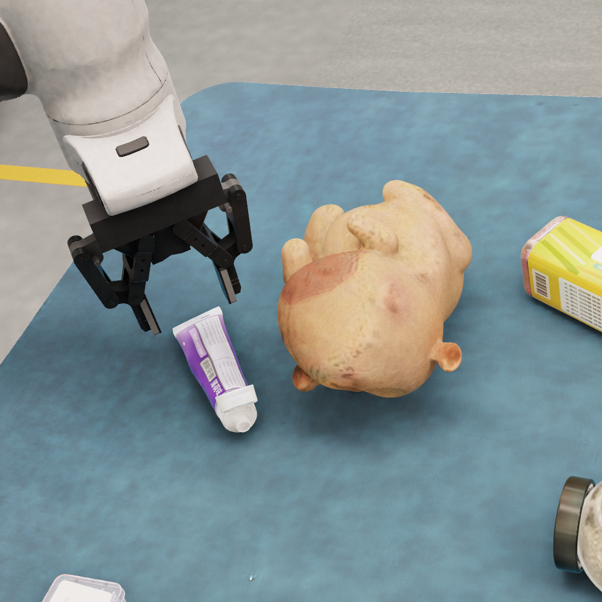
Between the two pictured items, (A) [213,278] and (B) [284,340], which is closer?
(B) [284,340]

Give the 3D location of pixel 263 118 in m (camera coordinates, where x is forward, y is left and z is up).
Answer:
(1.298, 0.042, 0.204)

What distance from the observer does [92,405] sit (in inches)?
40.43

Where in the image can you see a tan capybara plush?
(358, 294)

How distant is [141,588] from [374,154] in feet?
1.741

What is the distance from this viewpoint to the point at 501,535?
0.838m

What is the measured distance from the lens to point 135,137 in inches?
29.78

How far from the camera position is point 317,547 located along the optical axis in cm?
86.5

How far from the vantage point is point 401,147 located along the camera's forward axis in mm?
1202

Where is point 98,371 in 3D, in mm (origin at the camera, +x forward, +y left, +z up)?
(1058, 185, -64)

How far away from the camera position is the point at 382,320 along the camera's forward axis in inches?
33.10

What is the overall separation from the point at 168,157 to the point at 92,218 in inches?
2.56

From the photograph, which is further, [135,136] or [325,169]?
[325,169]

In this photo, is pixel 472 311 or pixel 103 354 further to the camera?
pixel 103 354

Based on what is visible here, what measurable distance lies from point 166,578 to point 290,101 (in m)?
0.621

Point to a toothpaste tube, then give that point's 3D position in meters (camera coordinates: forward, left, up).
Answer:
(201, 355), at (1.002, 0.086, -0.047)

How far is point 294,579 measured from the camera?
850 mm

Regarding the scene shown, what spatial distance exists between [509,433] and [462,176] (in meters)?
0.331

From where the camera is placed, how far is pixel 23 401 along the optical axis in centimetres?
105.0
